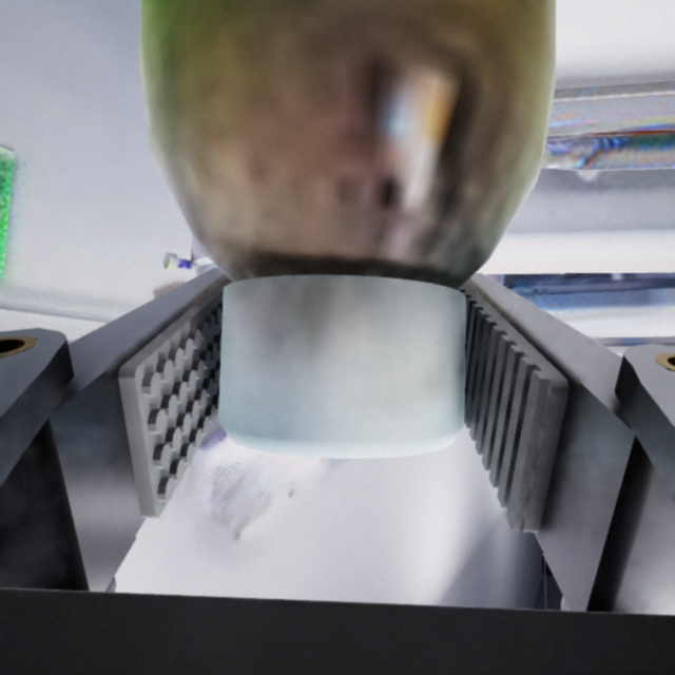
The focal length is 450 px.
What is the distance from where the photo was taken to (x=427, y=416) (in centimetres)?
6.7

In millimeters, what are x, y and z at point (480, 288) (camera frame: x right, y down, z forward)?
(28, -9, 88)

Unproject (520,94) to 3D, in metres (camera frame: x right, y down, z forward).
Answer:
(0.025, -0.033, 0.061)

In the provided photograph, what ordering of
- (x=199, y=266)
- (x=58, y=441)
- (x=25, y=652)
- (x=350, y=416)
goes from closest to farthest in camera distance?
(x=25, y=652) → (x=58, y=441) → (x=350, y=416) → (x=199, y=266)

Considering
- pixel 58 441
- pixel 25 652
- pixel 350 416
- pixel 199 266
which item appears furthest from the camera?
pixel 199 266

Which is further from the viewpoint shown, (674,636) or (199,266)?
(199,266)

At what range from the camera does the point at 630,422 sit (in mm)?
39

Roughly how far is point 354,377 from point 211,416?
0.099ft

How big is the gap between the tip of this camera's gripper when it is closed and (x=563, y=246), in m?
0.310

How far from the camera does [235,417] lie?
0.227ft

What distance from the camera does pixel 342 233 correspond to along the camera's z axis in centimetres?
6.1

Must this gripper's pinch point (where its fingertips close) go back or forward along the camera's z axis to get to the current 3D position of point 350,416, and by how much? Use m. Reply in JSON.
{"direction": "back", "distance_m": 0.043}

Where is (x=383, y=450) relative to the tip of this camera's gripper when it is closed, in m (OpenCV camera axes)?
(0.005, 0.020, -0.041)

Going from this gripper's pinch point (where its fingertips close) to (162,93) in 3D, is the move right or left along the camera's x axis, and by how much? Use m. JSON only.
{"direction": "left", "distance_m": 0.026}

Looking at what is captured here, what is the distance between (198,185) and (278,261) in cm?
1.6

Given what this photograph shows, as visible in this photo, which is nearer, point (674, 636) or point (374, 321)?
point (674, 636)

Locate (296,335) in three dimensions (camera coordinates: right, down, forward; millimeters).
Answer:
(-6, 0, 64)

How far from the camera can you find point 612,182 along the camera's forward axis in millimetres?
332

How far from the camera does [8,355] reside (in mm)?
41

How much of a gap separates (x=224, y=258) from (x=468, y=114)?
42 millimetres

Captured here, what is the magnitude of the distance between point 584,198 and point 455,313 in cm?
32.2

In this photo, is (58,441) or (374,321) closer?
(58,441)

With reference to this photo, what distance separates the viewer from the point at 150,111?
0.218ft

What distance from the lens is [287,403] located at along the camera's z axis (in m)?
0.064

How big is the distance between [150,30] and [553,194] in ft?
1.103

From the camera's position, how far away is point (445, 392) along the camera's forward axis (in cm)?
7.0

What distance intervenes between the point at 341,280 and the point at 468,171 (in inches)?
0.89
